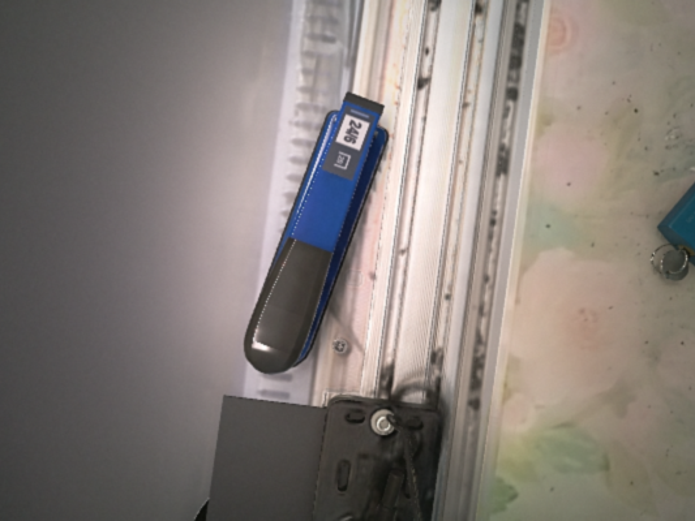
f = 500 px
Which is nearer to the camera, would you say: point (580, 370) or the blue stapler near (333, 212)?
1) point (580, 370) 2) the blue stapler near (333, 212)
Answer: 2
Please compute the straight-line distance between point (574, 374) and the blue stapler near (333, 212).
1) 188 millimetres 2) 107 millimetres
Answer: 1
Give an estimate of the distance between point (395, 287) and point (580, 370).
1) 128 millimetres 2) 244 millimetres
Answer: 1
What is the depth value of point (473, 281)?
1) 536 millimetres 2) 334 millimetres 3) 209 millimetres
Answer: 2
